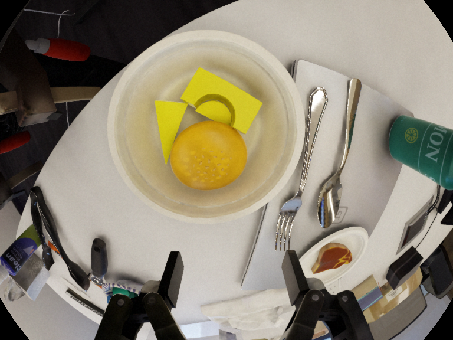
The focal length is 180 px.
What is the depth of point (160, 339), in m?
0.05
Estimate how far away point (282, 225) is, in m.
0.20
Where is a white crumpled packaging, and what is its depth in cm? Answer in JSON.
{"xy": [257, 323], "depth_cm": 30.0}
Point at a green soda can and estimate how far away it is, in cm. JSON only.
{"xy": [410, 143], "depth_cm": 12.6}
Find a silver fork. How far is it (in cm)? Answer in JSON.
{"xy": [317, 108], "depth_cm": 15.5}
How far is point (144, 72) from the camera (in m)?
0.12
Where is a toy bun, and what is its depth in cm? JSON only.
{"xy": [196, 152], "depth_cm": 14.0}
